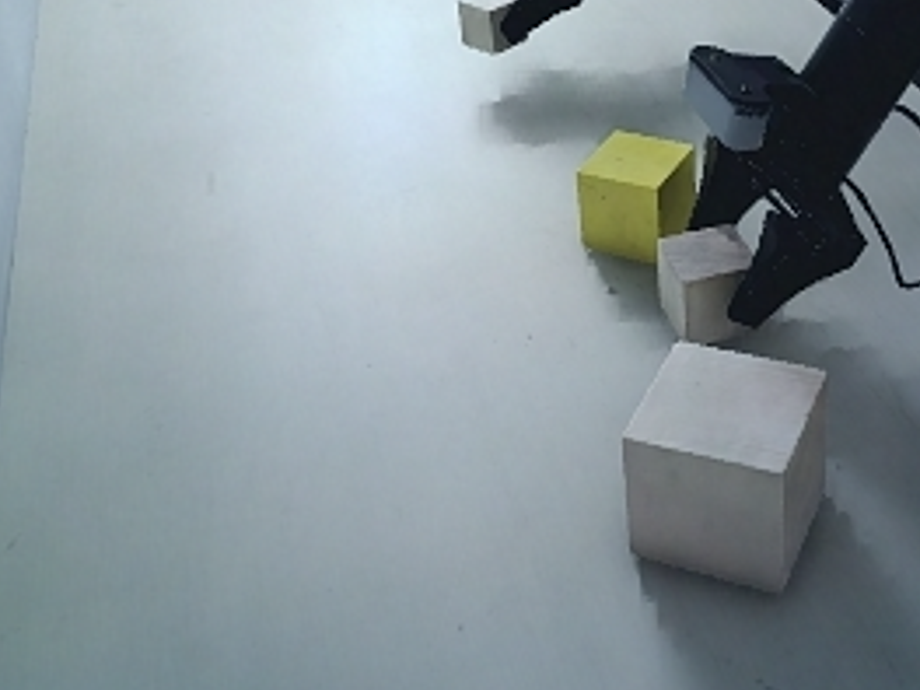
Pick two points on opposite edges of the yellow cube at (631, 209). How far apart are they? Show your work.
Physical span ≈ 8.2 cm
Opposite edges: (623, 255), (646, 136)
Apparent span = √((646 - 623)² + (255 - 136)²) = 121 px
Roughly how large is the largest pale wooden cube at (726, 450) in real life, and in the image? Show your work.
Physical span ≈ 11.0 cm
Opposite edges: (697, 570), (751, 354)
Apparent span = √((751 - 697)² + (570 - 354)²) = 223 px
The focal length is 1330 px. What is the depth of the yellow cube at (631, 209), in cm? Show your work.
Distance = focal length · physical span / apparent span = 1330 · 8.2 / 121 = 90.1 cm
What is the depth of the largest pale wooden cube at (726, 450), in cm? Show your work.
Distance = focal length · physical span / apparent span = 1330 · 11.0 / 223 = 65.6 cm
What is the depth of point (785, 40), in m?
1.160
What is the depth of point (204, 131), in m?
1.085
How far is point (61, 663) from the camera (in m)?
0.641
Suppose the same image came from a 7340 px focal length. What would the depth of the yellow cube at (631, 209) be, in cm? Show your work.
Distance = focal length · physical span / apparent span = 7340 · 8.2 / 121 = 497.4 cm
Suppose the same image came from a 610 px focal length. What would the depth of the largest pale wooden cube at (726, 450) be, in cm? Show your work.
Distance = focal length · physical span / apparent span = 610 · 11.0 / 223 = 30.1 cm
